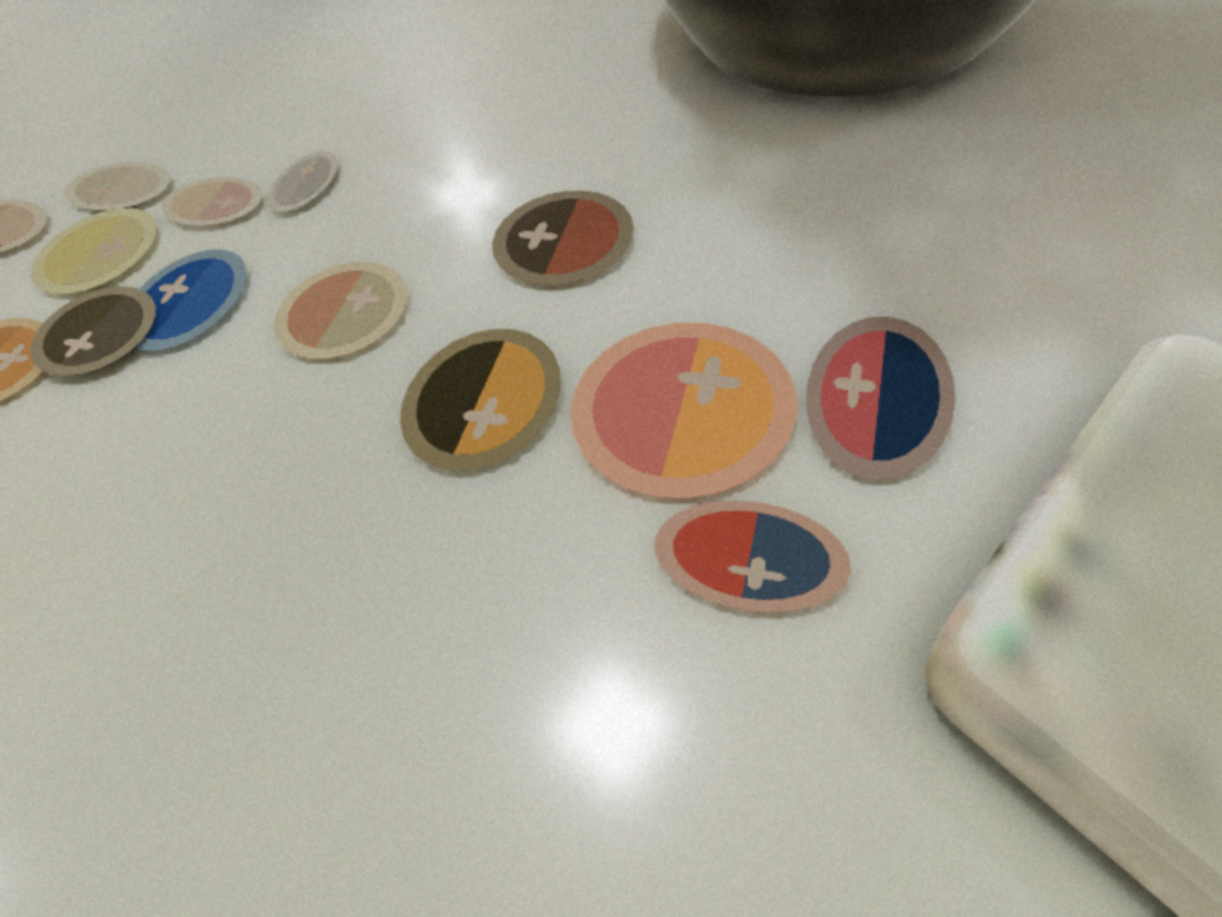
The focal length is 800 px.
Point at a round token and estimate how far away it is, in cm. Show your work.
Location: (330, 306)
Endpoints: (275, 334), (405, 286)
Apparent size = sqrt((405 - 275)**2 + (334 - 286)**2) = 139 px
Real size ~ 5.0 cm
Distance = focal length * real size / apparent size = 800 * 5.0 / 139 = 28.8 cm
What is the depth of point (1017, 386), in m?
0.239
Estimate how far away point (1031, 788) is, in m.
0.171
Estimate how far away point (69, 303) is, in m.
0.316
